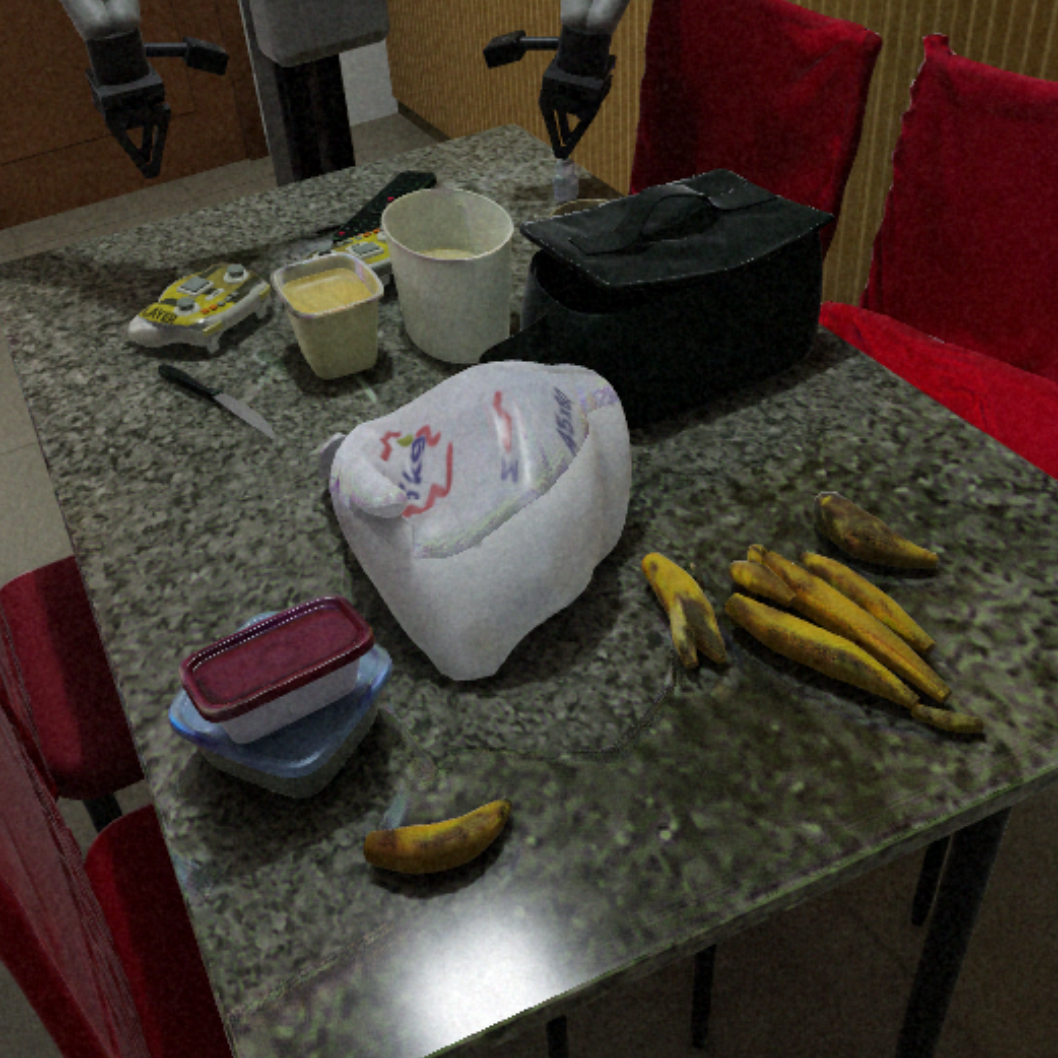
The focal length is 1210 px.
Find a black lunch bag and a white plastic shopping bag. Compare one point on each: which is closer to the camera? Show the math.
Black lunch bag: at (705, 332), depth ≈ 104.4 cm
White plastic shopping bag: at (502, 441), depth ≈ 86.6 cm
Compare the depths: 86.6 < 104.4
Closer to the camera: white plastic shopping bag
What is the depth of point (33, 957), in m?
0.734
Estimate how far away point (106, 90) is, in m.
1.220
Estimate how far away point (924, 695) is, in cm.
80.1
